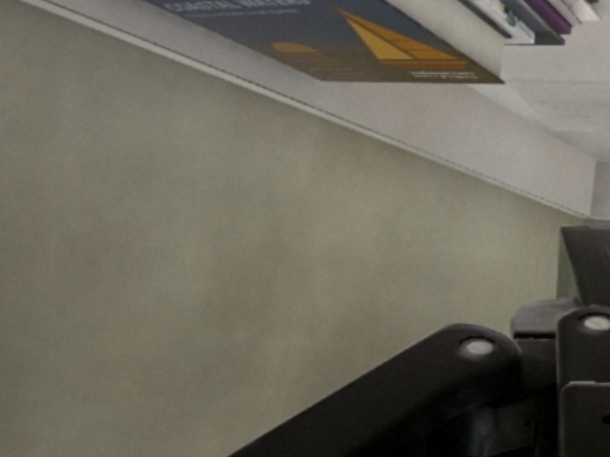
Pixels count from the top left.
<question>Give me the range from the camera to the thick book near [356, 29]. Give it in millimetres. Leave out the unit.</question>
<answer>640</answer>
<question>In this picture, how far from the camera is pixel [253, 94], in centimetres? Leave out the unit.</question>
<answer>82</answer>
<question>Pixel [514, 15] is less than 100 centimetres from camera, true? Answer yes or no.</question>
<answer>Yes.</answer>
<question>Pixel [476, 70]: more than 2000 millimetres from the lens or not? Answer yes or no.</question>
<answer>No.</answer>
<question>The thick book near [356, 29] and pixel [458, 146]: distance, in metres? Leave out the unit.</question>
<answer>0.48</answer>
